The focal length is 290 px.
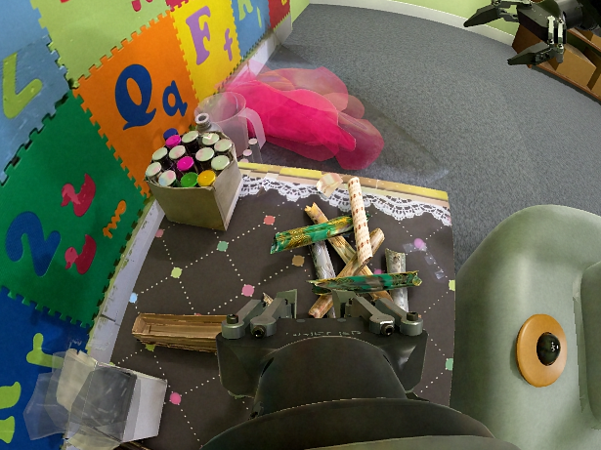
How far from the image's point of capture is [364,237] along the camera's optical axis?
0.293m

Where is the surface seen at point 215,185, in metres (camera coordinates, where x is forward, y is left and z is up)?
(0.294, 0.091, 0.042)

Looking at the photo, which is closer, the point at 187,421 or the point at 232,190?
the point at 187,421

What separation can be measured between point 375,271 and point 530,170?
2.720ft

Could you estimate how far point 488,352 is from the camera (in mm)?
287

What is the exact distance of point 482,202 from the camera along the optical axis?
2.198ft

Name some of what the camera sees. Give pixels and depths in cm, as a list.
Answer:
- cream roll [364, 230]: 29.9 cm
- green roll [323, 230]: 31.3 cm
- empty box [166, 332]: 26.8 cm
- pink tulle [329, 114]: 66.8 cm

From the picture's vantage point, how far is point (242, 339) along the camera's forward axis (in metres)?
0.111

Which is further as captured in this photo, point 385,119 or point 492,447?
point 385,119

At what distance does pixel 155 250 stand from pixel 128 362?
0.499 feet

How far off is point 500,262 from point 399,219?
0.167 m

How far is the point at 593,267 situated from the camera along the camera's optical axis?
0.832 ft

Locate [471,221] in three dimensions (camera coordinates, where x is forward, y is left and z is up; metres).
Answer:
(0.642, -0.437, 0.011)

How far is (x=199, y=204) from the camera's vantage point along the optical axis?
0.314 metres

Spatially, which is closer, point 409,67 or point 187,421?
point 187,421

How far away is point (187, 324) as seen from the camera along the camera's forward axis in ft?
0.888

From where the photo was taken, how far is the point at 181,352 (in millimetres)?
281

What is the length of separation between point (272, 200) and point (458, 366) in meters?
0.368
